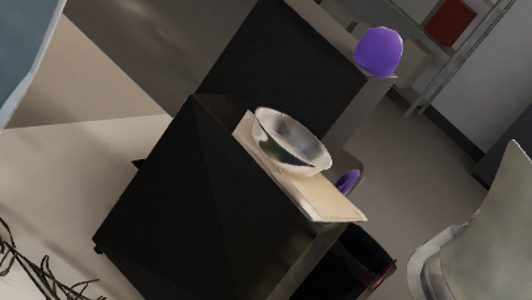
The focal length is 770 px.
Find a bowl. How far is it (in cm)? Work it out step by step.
Position in the image: (273, 129)
Endpoints: (254, 118), (322, 169)
Size in the image = sqrt((322 - 254)^2 + (169 - 118)^2) = 85 px
True size ≈ 20.5 cm
Distance from the camera = focal length * true size / size in the image = 770 * 20.5 / 85 = 185.7 cm
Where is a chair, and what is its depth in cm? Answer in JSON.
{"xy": [518, 236], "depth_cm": 209.3}
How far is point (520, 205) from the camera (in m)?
2.087
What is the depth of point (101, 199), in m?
2.288
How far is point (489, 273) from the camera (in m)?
2.160
